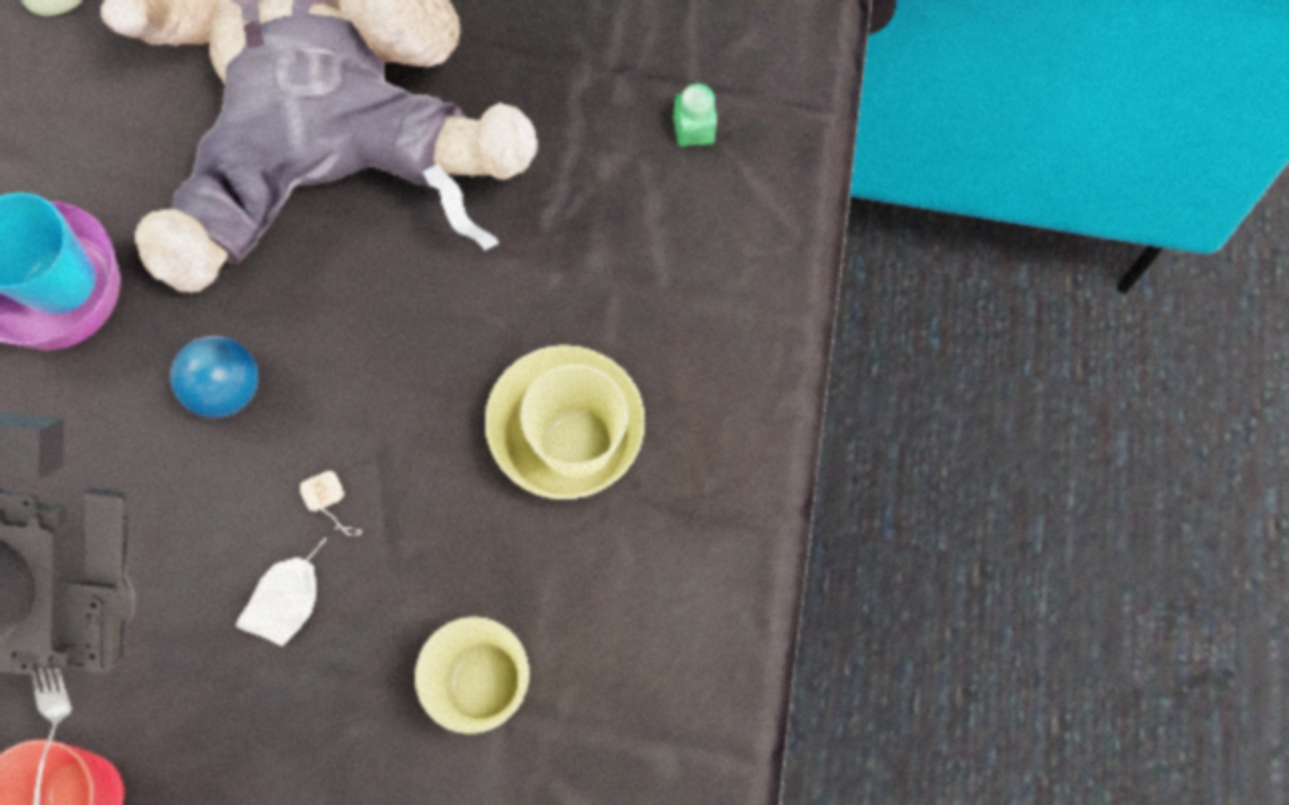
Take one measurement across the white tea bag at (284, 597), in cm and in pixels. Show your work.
Actual span ≈ 6.6 cm
Edge pixels: (262, 637), (308, 557)
Span in pixels = √((308 − 262)² + (637 − 557)²) = 92 px
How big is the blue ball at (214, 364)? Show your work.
Actual span ≈ 6.1 cm
Edge pixels: (214, 336), (214, 418)
Span in pixels = 418 − 336 = 82 px
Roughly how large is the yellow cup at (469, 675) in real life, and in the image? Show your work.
Actual span ≈ 7.7 cm
Edge pixels: (414, 675), (529, 675)
Span in pixels = 529 − 414 = 115 px
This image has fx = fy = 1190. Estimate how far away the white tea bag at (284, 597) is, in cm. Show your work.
Distance from the camera = focal length × actual span ÷ span in pixels = 1190 × 6.6 ÷ 92 = 85.4 cm
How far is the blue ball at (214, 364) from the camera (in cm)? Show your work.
Distance from the camera = focal length × actual span ÷ span in pixels = 1190 × 6.1 ÷ 82 = 88.5 cm
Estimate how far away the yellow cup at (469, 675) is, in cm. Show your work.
Distance from the camera = focal length × actual span ÷ span in pixels = 1190 × 7.7 ÷ 115 = 79.7 cm
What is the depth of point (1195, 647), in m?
1.470
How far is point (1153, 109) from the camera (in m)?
1.244
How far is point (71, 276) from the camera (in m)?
0.894
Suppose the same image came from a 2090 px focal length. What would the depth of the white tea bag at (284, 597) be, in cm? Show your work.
Distance from the camera = focal length × actual span ÷ span in pixels = 2090 × 6.6 ÷ 92 = 149.9 cm
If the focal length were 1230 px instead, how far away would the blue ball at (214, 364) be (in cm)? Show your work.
Distance from the camera = focal length × actual span ÷ span in pixels = 1230 × 6.1 ÷ 82 = 91.5 cm
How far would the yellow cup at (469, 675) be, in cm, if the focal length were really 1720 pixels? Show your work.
Distance from the camera = focal length × actual span ÷ span in pixels = 1720 × 7.7 ÷ 115 = 115.2 cm
